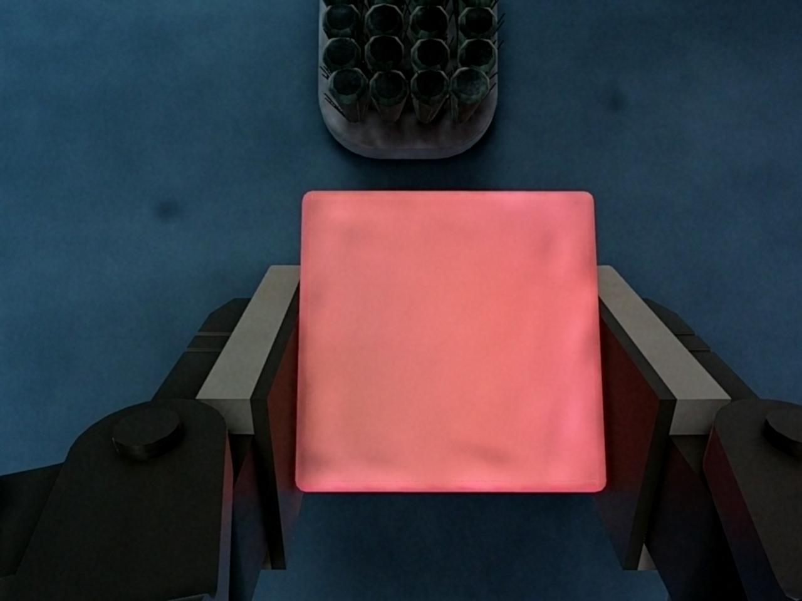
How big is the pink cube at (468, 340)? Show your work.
True size ~ 3.5 cm
Edge pixels: (298, 340), (600, 341)
Size in the image = sqrt((600 - 298)**2 + (341 - 340)**2) = 302 px
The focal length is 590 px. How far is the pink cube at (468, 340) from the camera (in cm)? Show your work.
Distance from the camera = focal length * true size / size in the image = 590 * 3.5 / 302 = 6.8 cm
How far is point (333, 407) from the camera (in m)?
0.069
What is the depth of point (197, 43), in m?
0.134
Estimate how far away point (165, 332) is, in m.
0.127
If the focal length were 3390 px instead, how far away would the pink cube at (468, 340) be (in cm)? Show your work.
Distance from the camera = focal length * true size / size in the image = 3390 * 3.5 / 302 = 39.3 cm
